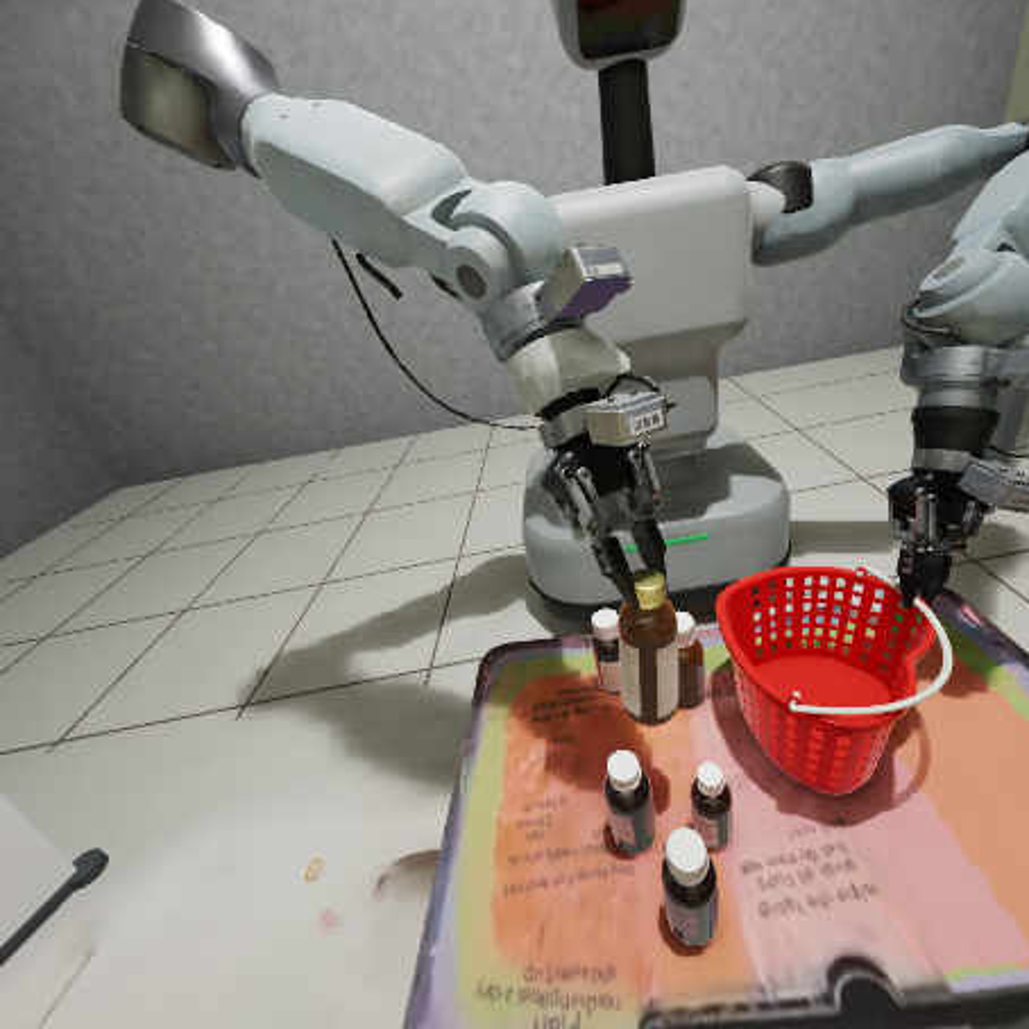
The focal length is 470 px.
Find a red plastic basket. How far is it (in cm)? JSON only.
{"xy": [794, 699], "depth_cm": 38.5}
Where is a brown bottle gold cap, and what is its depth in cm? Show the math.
Location: (649, 647)
Edges: (619, 664), (677, 664)
Size in the image = 677 − 619 = 58 px
Physical size ≈ 4.7 cm
Depth = focal length × physical size ÷ size in the image = 470 × 4.7 ÷ 58 = 38.1 cm
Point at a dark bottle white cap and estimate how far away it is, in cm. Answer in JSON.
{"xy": [719, 810], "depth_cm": 39.3}
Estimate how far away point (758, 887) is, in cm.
38.9
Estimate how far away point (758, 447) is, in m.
1.663
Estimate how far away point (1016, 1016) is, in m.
0.309
